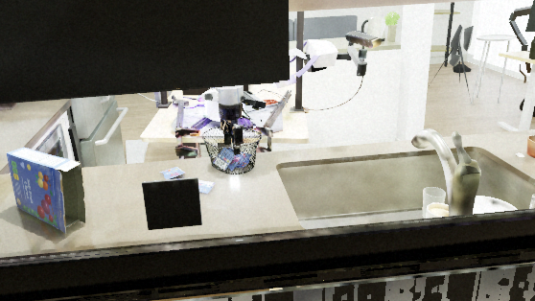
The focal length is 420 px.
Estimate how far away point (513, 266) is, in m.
0.929
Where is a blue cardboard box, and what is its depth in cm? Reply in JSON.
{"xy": [49, 181], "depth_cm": 107.5}
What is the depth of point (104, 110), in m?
2.846
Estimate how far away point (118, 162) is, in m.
3.110
